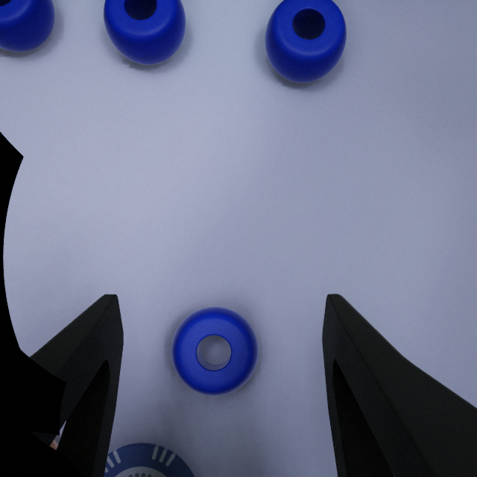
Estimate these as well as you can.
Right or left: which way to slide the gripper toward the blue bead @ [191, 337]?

left

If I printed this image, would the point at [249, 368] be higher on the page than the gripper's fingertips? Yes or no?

no

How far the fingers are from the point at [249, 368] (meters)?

about 0.051 meters

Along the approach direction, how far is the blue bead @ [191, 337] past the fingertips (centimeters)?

about 3.0 centimeters

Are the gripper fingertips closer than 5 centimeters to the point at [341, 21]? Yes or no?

no

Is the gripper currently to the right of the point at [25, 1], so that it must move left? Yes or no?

yes

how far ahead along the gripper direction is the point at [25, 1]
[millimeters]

about 105 millimeters

